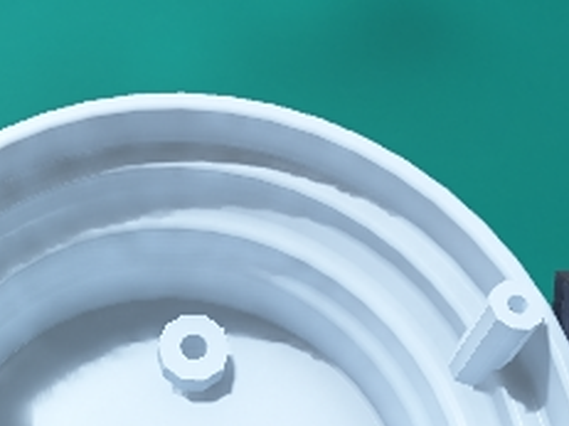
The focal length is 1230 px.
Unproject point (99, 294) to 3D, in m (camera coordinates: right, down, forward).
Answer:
(-0.017, 0.008, 0.114)

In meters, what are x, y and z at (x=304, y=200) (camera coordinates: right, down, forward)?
(0.002, -0.001, 0.106)

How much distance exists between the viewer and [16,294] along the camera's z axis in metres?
0.106

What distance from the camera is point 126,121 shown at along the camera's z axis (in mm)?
101

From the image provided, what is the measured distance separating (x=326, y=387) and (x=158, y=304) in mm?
17

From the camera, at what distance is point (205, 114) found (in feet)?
0.333

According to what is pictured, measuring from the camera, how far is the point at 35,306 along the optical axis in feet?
0.359

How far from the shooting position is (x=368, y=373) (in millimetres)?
112

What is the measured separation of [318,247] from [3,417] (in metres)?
0.033

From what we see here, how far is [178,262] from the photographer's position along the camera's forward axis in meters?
0.112

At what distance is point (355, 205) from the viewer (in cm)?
10.5

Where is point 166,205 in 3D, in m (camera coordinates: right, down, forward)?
(-0.010, -0.001, 0.108)

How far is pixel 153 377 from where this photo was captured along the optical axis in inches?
4.51

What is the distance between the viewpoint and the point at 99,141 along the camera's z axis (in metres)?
0.103

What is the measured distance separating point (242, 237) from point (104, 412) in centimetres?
2.1

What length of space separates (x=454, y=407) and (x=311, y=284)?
16mm
